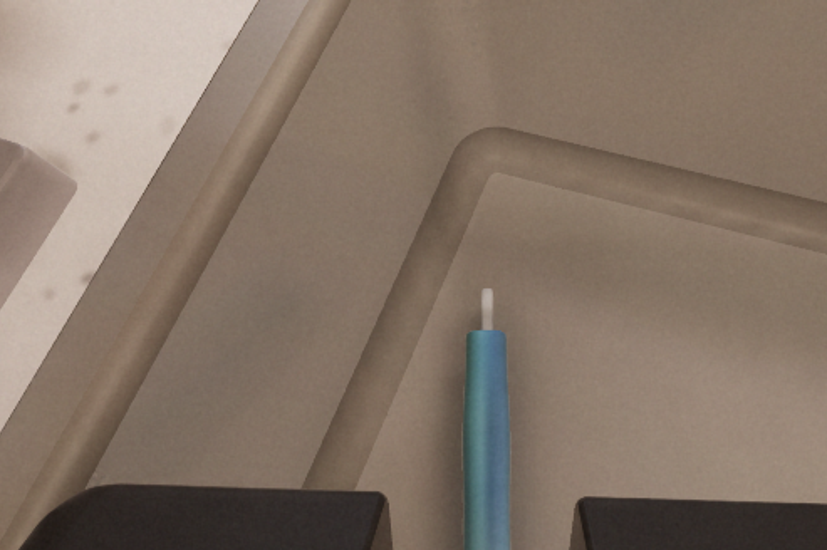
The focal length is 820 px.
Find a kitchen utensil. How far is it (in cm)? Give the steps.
Location: (478, 445)
Edge pixels: (461, 446), (511, 446)
Size in pixels = 511 - 461 = 50 px
Actual size: about 1.0 cm
Depth = focal length * actual size / size in pixels = 820 * 1.0 / 50 = 16.4 cm
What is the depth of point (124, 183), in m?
0.137
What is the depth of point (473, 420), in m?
0.166
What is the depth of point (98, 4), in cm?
15.5
